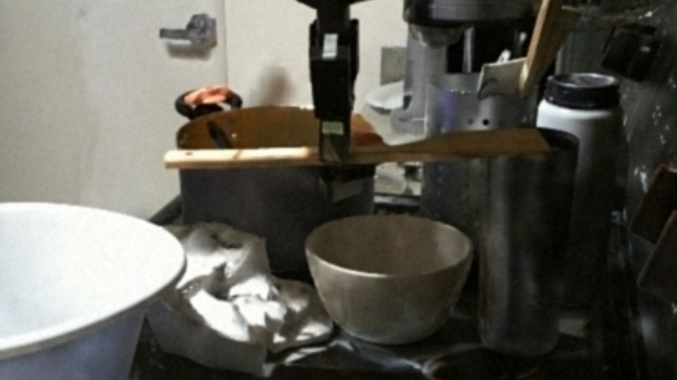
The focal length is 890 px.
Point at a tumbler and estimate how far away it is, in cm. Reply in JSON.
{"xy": [540, 185], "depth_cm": 73.7}
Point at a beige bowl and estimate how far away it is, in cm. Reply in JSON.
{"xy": [361, 258], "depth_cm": 91.4}
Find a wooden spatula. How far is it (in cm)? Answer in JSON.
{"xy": [519, 138], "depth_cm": 69.0}
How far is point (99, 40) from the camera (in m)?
2.42
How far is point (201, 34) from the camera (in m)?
2.27
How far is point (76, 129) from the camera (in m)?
2.53
